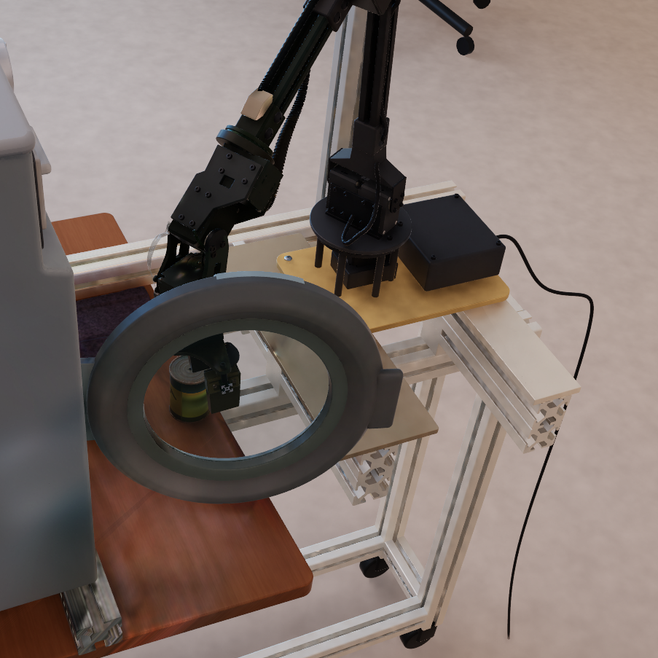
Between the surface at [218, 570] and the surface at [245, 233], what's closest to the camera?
the surface at [218, 570]
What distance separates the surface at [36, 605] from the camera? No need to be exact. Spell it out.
eighty-eight centimetres
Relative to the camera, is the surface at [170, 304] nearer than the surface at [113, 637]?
yes
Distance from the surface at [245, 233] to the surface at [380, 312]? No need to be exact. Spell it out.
twenty-four centimetres
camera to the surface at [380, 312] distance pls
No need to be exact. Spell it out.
one hundred eight centimetres
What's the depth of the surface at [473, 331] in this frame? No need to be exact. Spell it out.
one hundred eleven centimetres
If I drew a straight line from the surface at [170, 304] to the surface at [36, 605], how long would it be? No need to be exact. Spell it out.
thirty-three centimetres
